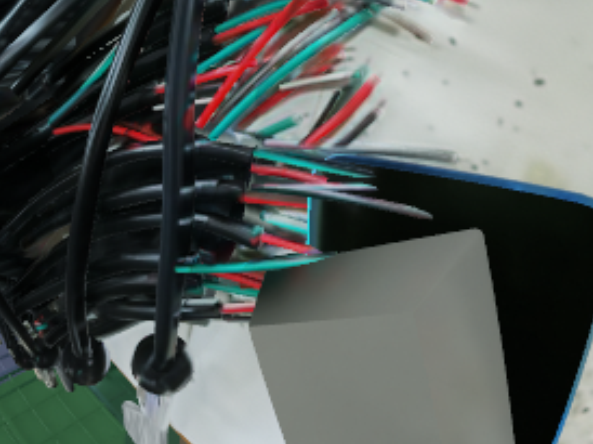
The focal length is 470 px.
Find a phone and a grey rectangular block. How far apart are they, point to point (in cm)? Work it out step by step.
Phone: pixel (552, 295), depth ≈ 9.5 cm
Grey rectangular block: pixel (369, 336), depth ≈ 9.1 cm
Difference across the image ≈ 4.0 cm
Depth difference = 9.5 - 9.1 = 0.4 cm
Total distance = sqrt(difference across the image^2 + depth difference^2) = sqrt(4.0^2 + 0.4^2) = 4.0 cm
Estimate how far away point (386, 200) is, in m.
0.11
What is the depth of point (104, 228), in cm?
15.4
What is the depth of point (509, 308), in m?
0.10
